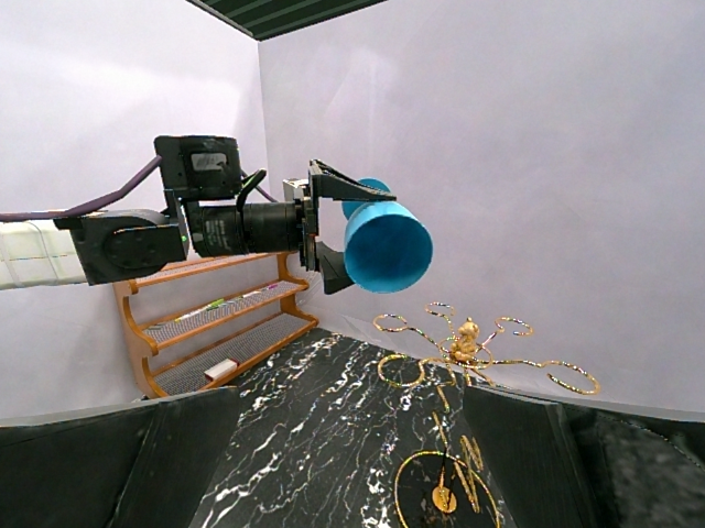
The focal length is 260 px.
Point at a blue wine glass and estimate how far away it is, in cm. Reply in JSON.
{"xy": [392, 260], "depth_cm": 30.6}
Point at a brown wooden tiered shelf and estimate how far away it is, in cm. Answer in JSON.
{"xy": [141, 344], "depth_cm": 57.4}
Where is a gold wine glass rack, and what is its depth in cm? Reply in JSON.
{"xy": [435, 486], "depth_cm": 43.7}
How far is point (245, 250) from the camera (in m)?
0.28
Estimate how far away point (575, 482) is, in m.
0.06
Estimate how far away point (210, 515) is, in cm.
41.2
